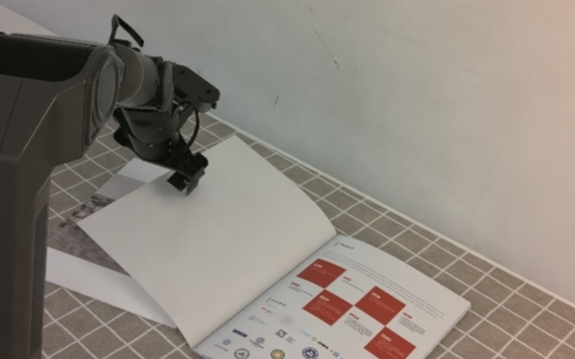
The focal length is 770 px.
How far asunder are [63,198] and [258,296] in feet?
1.14

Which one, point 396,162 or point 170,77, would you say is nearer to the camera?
point 170,77

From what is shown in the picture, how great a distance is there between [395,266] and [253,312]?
206 mm

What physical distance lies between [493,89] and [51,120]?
1.980 feet

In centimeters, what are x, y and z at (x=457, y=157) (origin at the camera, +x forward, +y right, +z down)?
(104.3, 23.0, -3.0)

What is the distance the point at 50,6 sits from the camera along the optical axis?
156.2cm

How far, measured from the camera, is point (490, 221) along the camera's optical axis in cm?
105.0

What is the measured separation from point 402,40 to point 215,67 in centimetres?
38.8

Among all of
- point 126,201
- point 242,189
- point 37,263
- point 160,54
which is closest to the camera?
point 37,263

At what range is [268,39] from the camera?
1.19 m

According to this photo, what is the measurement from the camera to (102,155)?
1.23 m

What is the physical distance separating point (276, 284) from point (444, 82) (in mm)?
343

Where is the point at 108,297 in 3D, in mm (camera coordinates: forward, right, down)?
(963, -223, 147)

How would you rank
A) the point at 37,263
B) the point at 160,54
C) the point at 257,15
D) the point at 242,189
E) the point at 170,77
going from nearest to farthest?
the point at 37,263 → the point at 170,77 → the point at 242,189 → the point at 257,15 → the point at 160,54

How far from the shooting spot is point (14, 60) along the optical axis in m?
0.56

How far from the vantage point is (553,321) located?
0.98 metres

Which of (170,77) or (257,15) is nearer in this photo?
(170,77)

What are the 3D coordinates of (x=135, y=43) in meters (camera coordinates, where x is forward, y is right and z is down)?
(1.421, -0.279, -0.249)

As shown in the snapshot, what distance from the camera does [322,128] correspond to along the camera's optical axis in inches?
46.86

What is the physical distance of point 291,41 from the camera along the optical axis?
1159 mm

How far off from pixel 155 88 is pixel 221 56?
1.619ft

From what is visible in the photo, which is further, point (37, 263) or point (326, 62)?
point (326, 62)

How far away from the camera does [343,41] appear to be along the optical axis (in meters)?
1.09
